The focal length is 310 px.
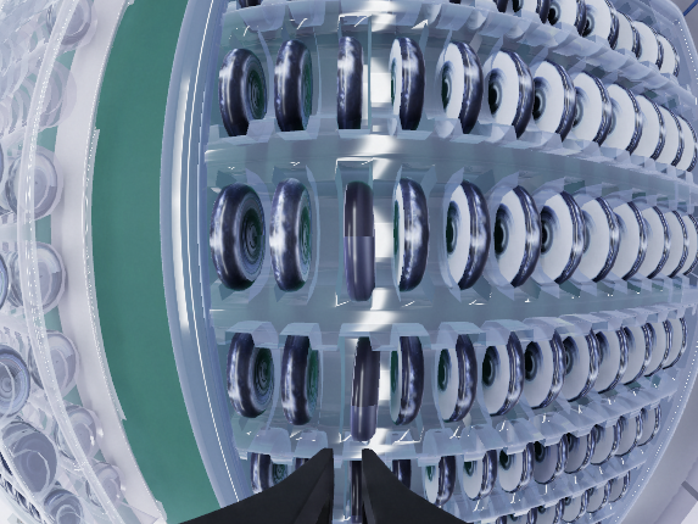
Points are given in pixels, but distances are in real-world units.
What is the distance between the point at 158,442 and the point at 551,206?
250 mm

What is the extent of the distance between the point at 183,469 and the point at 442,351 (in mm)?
185

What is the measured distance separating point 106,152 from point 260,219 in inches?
4.36

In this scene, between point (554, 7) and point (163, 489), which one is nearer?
point (554, 7)

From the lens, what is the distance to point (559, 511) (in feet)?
0.34

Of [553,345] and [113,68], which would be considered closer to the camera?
[553,345]

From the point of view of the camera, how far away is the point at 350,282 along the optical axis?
3.43 inches

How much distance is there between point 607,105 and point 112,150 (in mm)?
234

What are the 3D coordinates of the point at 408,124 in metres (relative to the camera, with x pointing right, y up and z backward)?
(0.019, 0.045, -0.093)

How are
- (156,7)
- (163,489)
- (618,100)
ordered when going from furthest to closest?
(163,489)
(156,7)
(618,100)

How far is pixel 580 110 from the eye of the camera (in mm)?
92

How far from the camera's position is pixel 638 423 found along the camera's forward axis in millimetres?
98

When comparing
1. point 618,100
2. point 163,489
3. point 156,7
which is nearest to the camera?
point 618,100

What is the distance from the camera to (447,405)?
0.10m

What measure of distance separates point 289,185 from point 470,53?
0.07m

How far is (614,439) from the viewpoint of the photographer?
3.86 inches

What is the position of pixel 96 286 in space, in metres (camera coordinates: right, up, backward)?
(-0.148, -0.015, -0.139)

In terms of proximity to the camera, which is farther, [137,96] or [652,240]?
[137,96]

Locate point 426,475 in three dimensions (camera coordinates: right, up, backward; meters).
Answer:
(0.038, -0.107, -0.125)

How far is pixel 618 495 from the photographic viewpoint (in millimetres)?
104

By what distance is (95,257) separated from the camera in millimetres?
137

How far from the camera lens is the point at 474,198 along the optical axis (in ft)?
0.29

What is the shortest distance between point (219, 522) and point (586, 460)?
16.4 centimetres
